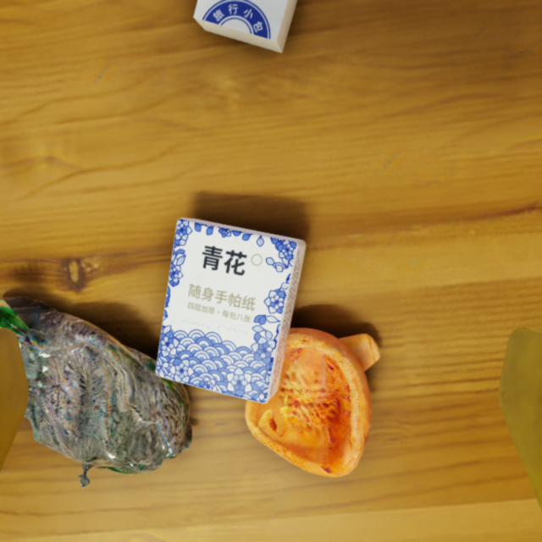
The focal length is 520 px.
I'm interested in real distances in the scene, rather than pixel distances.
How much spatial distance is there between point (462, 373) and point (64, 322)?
0.15 metres

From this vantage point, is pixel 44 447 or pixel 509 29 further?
pixel 44 447

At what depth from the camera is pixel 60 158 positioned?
0.645 ft

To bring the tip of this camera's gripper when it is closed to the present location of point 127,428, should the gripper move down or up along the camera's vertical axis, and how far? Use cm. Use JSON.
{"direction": "down", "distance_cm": 4.0}

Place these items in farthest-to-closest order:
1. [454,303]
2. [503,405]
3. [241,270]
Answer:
[454,303] > [241,270] > [503,405]

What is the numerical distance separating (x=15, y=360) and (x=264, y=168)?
129mm

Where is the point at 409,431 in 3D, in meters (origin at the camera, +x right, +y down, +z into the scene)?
(0.056, 0.064, 0.209)

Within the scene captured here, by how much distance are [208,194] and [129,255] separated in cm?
3.9

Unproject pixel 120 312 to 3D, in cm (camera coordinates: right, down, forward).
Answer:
(-5.9, 1.7, 20.6)

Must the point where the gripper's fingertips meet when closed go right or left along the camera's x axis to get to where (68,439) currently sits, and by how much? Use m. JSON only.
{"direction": "left", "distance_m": 0.070}

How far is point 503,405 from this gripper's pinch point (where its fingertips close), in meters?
0.04

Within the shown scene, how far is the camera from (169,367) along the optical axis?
188 millimetres

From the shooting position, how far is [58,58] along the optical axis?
19.0 centimetres

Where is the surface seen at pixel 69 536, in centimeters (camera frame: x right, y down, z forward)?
(-8.7, 11.5, 22.5)

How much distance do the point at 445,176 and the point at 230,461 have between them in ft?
0.46

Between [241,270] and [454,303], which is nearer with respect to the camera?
[241,270]

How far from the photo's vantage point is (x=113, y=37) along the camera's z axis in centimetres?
18.8

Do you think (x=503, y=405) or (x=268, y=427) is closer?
(x=503, y=405)

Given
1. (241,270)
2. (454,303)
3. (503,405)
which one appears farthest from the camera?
(454,303)

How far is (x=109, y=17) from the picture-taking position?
0.19m

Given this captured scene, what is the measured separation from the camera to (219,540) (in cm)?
22.2

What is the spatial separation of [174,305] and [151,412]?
0.132 ft

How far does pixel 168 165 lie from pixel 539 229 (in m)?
0.14

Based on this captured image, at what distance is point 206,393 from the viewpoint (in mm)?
211

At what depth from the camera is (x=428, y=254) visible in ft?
0.65

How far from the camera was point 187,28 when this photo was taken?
7.34 inches

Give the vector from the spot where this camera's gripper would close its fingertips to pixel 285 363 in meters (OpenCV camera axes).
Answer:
(0.007, 0.021, 0.118)
